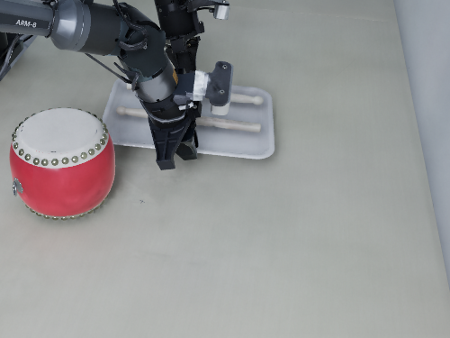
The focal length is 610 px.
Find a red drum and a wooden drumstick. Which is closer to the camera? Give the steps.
Red drum: pixel (67, 184), depth ~ 75.1 cm
Wooden drumstick: pixel (229, 124), depth ~ 94.1 cm
Depths: 75.1 < 94.1
Closer: red drum
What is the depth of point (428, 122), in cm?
92.5
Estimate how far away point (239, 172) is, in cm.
88.9
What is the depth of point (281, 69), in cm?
113.2
